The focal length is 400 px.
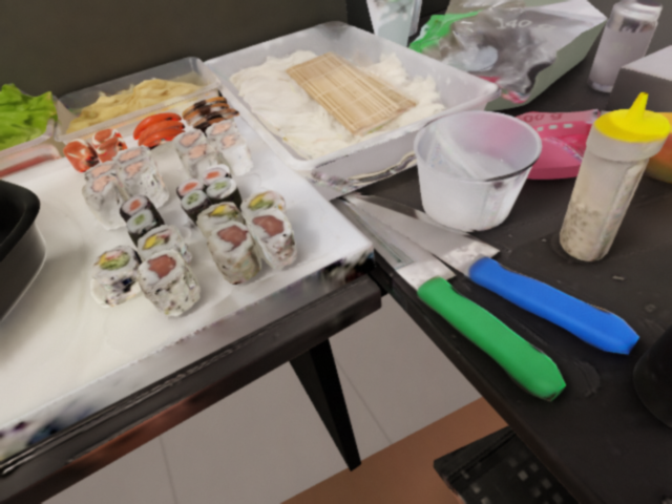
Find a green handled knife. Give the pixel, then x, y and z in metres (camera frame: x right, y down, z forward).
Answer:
(523, 372), at (0.144, 0.092, 0.307)

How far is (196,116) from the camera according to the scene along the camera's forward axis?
1.837 feet

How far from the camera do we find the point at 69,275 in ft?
1.304

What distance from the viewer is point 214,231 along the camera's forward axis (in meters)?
0.355

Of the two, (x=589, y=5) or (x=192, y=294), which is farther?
(x=589, y=5)

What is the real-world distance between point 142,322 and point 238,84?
0.489 m

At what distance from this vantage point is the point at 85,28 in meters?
0.637

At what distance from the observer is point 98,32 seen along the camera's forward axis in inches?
25.48

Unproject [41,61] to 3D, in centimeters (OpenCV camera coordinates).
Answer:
(-46.8, -30.3, 63.5)

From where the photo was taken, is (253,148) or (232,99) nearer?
(253,148)

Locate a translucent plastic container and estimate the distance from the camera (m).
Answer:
(476, 169), 0.500 m

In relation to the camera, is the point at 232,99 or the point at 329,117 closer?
the point at 232,99

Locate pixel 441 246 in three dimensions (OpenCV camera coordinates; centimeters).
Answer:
(11.3, -0.6, 42.8)

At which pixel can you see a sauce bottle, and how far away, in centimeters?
(590, 217), 36.2 centimeters

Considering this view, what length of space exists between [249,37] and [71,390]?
0.687 meters

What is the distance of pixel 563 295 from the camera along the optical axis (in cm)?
35.0

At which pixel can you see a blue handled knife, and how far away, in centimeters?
(463,248), 42.2 centimeters

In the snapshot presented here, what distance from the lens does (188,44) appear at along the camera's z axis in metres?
0.720

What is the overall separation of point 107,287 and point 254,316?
0.128m

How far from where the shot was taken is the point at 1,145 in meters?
0.550

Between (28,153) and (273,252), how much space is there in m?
0.435

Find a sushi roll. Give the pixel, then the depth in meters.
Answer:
(133, 171), 0.442 meters
